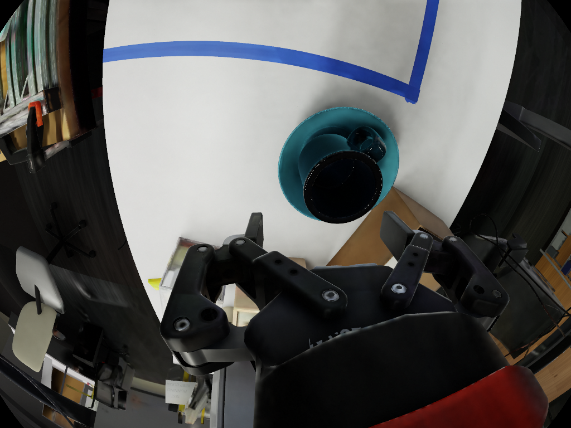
Q1. What's the distance from my viewpoint to the point at x=502, y=96? Round it. Tell me briefly.
A1. 29 centimeters or so.

Q2. For this image, is the dark mug at x=329, y=175 less than 20 centimeters away from the camera? Write 1 for yes and 0 for no.
A2. 0

Q3. If I'm looking through this camera, how far away is the office chair at x=37, y=266? Round it. Tell me briefly.
A3. Estimated at 77 centimeters.

Q4. Which one is more distant from the lens: the point at x=134, y=33 or the point at x=458, y=127? Answer in a sentence.
A4. The point at x=458, y=127 is more distant.

